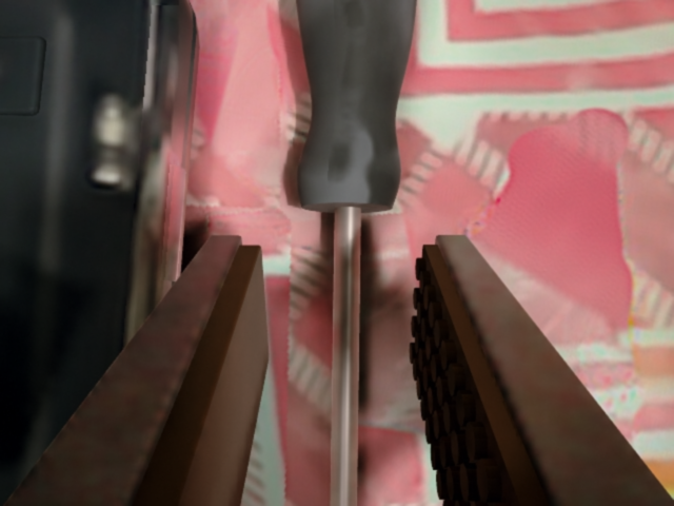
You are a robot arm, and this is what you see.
**Tell me how far into the scene the dark grey handled screwdriver seen at [370, 55] sits, measured from the camera. In inches, please.**
Approximately 3.7 inches.

**Need depth of the spot at pixel [391, 248] from the camera. In inches, please.**
Approximately 4.4 inches.

**Judge whether the spot at pixel [79, 283] lies more than 2.4 inches away from the camera.**
Yep.

**If you stretched a string from the spot at pixel [379, 261] straight to the spot at pixel [79, 283], how long would it be (inches)?**
Approximately 2.3 inches.

